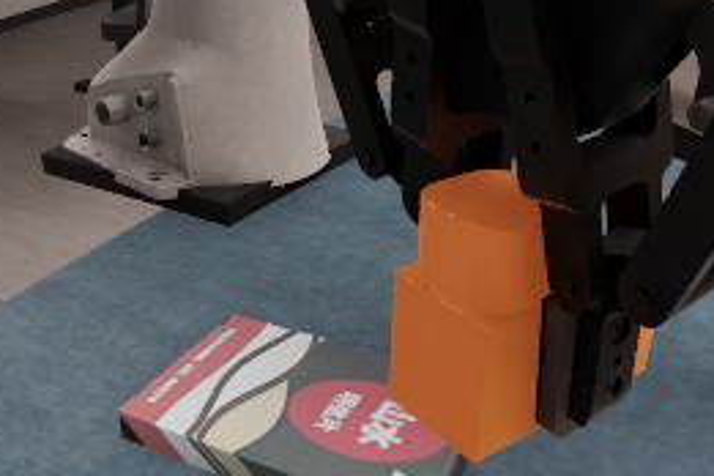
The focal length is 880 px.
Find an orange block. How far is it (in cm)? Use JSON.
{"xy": [469, 340], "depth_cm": 18.1}
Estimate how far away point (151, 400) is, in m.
0.408
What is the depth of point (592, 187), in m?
0.156
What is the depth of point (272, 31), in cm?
57.3
